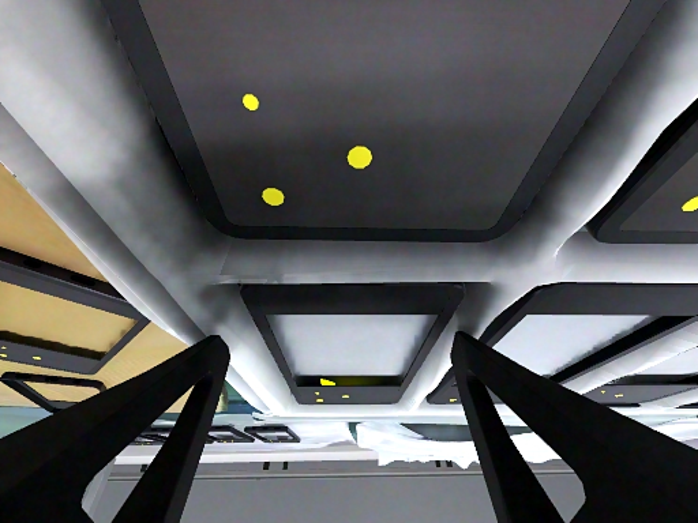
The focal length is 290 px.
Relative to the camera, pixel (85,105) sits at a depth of 0.04m.
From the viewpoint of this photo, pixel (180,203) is 0.07m away.
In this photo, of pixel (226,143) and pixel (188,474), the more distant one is pixel (188,474).
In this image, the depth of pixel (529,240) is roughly 0.07m.
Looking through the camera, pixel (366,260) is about 0.08m away.
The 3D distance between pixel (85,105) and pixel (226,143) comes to 0.02m.
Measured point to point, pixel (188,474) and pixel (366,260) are 0.08m apart.
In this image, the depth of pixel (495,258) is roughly 0.08m.
